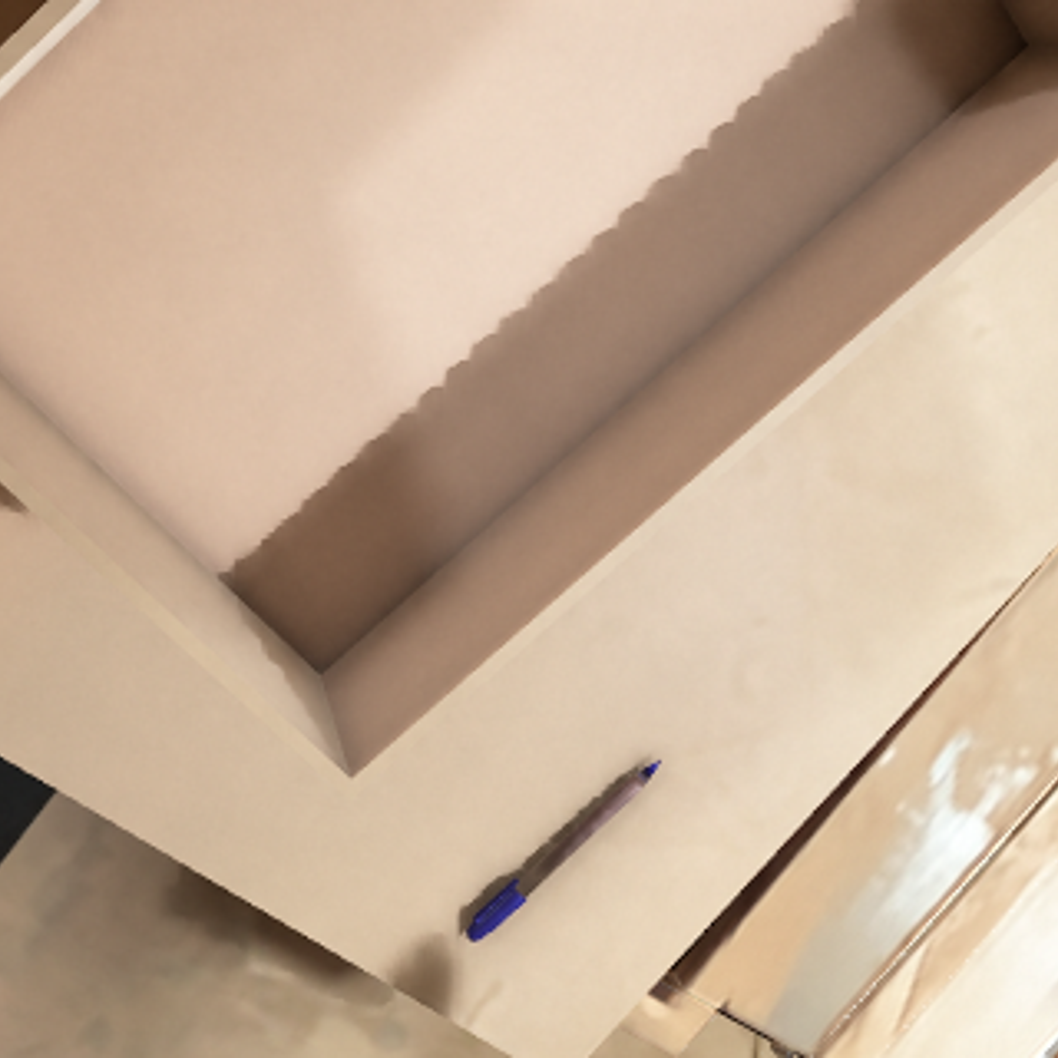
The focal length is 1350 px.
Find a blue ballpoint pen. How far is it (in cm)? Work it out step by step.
Position in the image: (474, 934)
Edges: (468, 938), (646, 767)
Apparent size = √((646 − 468)² + (938 − 767)²) = 247 px
Physical size ≈ 12.4 cm
Distance from the camera = focal length × physical size / apparent size = 1350 × 12.4 / 247 = 67.8 cm
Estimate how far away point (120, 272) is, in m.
0.448
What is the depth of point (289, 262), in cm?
45.7
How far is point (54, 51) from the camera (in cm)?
42.3
